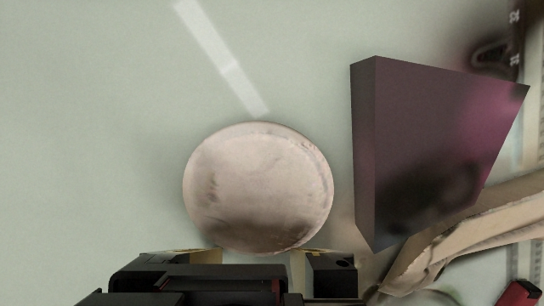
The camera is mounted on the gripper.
Please report the distance between the lens and the small pinkish-white disc @ [237, 179]. Measure in m. Leave out the unit. 0.128
The dark purple block @ [456, 125] is how far from the camera, in m? Leave out the unit. 0.099
please estimate depth for the spot at [468, 152]
Measure in m. Leave out the unit. 0.104
Could you check which is nearer to the camera, the spot at [522, 182] or the spot at [376, 139]? spot at [376, 139]
